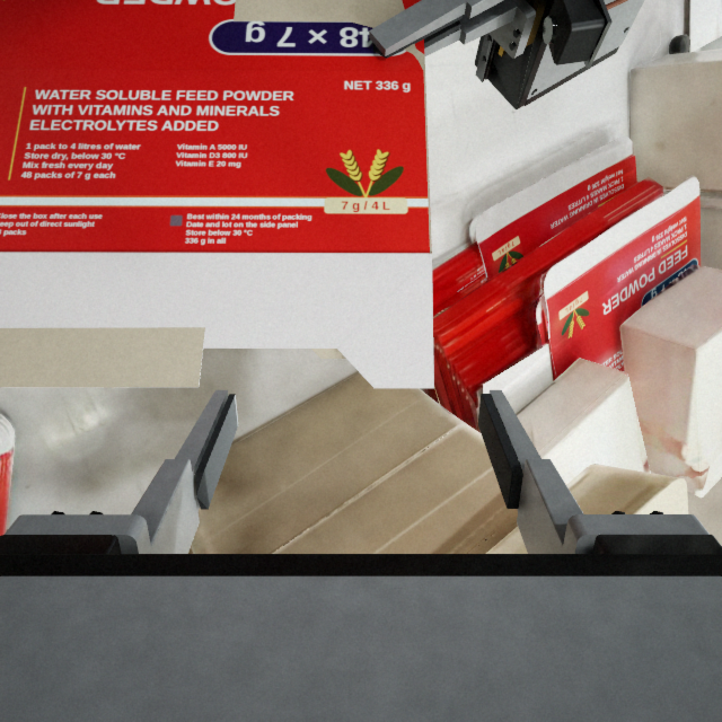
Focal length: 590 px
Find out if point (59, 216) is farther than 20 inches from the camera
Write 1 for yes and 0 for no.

0

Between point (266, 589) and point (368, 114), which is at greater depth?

Point (368, 114)

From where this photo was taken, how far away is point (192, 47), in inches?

10.9 inches

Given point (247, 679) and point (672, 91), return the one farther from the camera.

Point (672, 91)

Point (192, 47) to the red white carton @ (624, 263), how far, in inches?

17.2 inches

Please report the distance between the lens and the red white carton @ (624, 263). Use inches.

22.0 inches

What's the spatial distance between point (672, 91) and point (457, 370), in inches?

15.0 inches

